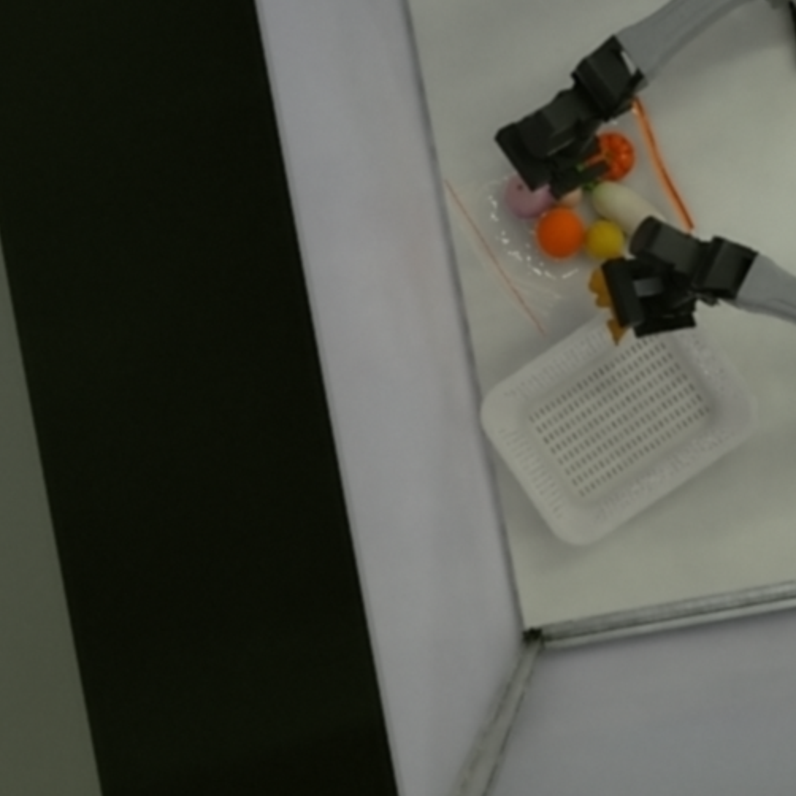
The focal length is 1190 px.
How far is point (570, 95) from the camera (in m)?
1.493
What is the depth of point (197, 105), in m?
2.713
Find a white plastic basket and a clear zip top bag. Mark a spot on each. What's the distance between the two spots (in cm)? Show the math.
White plastic basket: pixel (723, 416), depth ≈ 182.2 cm
Clear zip top bag: pixel (481, 211), depth ≈ 184.4 cm
Gap across the image ≈ 49.1 cm
Depth gap = 184.4 - 182.2 = 2.2 cm
Distance = √(gap across the image² + depth gap²) = √(49.1² + 2.2²) = 49.1 cm
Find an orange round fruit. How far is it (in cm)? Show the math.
Location: (560, 241)
Edges: (542, 251), (577, 215)
Apparent span = √((577 - 542)² + (251 - 215)²) = 50 px
Actual span ≈ 7.6 cm
Depth = focal length · actual span / apparent span = 1190 · 7.6 / 50 = 180.9 cm
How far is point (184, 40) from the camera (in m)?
2.717
